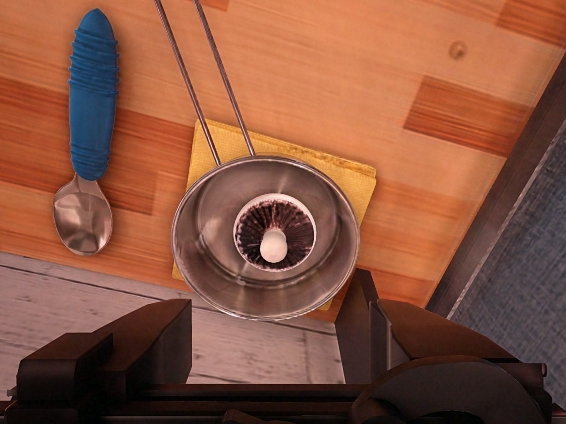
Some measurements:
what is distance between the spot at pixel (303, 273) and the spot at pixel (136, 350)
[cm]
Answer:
around 17.5 centimetres
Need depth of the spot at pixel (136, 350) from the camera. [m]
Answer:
around 0.073 metres
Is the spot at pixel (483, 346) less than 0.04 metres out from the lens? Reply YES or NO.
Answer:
NO
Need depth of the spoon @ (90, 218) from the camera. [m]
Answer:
around 0.231 metres
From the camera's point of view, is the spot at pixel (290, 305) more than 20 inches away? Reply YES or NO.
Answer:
NO
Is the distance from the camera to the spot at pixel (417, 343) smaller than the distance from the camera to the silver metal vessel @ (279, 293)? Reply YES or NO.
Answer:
YES
